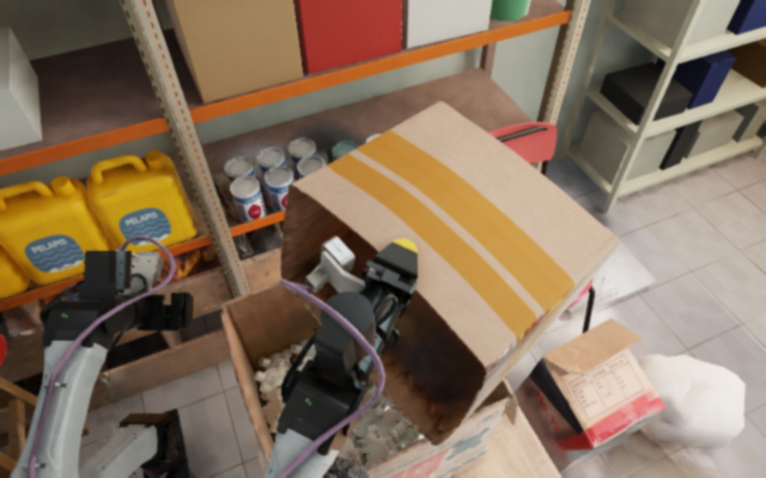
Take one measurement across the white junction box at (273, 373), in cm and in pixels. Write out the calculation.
Real size ~ 7.8 cm
Opposite edges: (257, 380), (288, 367)
Size in the image = sqrt((288 - 257)**2 + (380 - 367)**2) = 34 px
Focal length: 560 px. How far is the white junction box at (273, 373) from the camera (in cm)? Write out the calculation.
Distance from the camera = focal length * real size / size in the image = 560 * 7.8 / 34 = 128.5 cm
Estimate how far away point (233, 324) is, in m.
1.237
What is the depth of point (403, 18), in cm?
153.0
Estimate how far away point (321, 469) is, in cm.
60.2
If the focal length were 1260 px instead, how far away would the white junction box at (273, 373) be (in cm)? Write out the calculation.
Distance from the camera = focal length * real size / size in the image = 1260 * 7.8 / 34 = 289.1 cm
